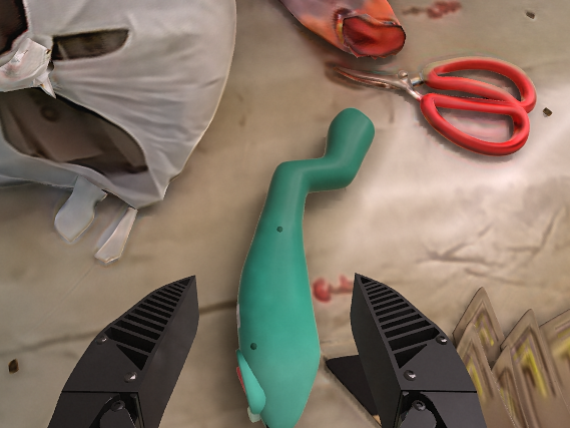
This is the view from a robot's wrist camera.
(1) Estimate how far the green electric cutter located at column 286, row 312 lies from the red scissors located at column 511, row 108 in the physical scene.
Solution: 27.3 cm
(2) Estimate how far pixel column 10, row 346 lies from pixel column 264, row 149 in the physical scene.
Solution: 23.7 cm
(3) Estimate how far pixel column 449, row 409 lies from pixel column 310, row 323 in the physical scene.
Solution: 13.3 cm
(4) Estimate how far pixel column 182, row 86 lies from pixel column 427, row 146 in the physical scene.
Solution: 21.0 cm
(5) What's farther from the viewpoint: the green electric cutter located at column 286, row 312 or pixel column 449, row 409?
Solution: The green electric cutter located at column 286, row 312
(6) What distance separates the red scissors located at column 511, row 108 from the camera?
Solution: 32.8 cm
(7) camera to pixel column 427, row 146 distance pls
Solution: 32.5 cm
(8) What's the distance to pixel column 10, row 346 from the camera position?
Solution: 25.7 cm
